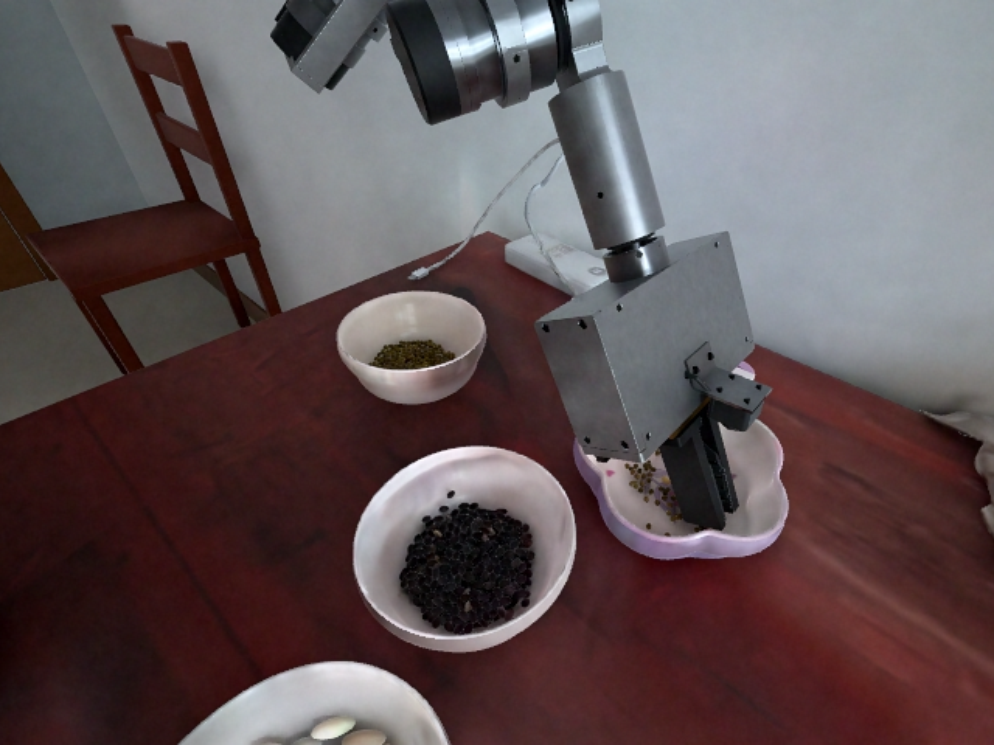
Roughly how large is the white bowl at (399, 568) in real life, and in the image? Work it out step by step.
Real size ~ 12.0 cm
Opposite edges: (352, 549), (574, 549)
Apparent size = 574 - 352 = 222 px
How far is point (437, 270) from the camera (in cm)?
61.5
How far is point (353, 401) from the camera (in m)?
0.427
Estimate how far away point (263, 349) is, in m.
0.475
